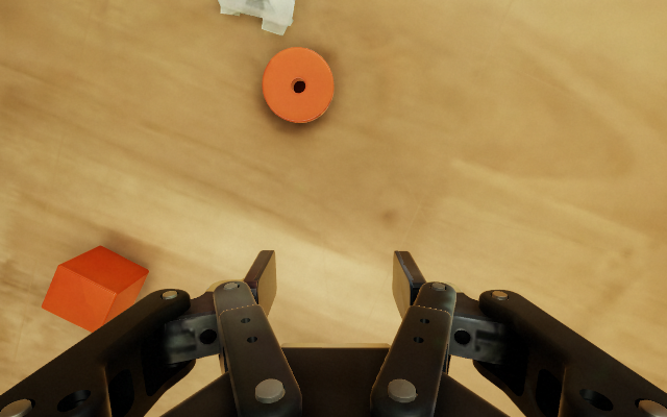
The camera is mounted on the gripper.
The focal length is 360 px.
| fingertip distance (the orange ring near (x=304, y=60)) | 10.4 cm |
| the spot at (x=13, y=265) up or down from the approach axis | down |
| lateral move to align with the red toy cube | 12.0 cm to the left |
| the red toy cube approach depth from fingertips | 2.0 cm |
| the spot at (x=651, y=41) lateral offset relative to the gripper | 16.4 cm to the right |
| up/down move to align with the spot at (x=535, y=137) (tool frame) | 6.0 cm up |
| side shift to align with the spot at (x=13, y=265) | 19.6 cm to the left |
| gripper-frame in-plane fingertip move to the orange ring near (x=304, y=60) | 1.5 cm to the left / 9.8 cm up |
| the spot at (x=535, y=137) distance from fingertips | 13.2 cm |
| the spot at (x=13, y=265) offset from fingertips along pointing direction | 4.4 cm |
